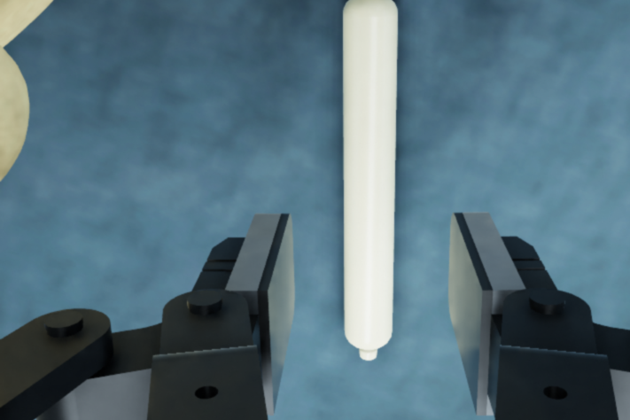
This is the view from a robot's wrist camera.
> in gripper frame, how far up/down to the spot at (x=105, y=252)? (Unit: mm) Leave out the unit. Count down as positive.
19
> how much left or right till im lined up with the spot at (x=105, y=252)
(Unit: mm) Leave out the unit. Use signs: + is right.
-68
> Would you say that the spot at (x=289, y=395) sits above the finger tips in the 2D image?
no
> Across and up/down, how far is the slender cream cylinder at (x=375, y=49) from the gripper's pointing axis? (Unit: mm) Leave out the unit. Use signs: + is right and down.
1, -36
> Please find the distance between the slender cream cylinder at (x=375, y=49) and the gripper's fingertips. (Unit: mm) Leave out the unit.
53
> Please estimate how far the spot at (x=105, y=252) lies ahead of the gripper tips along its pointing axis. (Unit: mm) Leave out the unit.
52
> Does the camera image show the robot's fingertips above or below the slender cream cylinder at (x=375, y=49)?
below
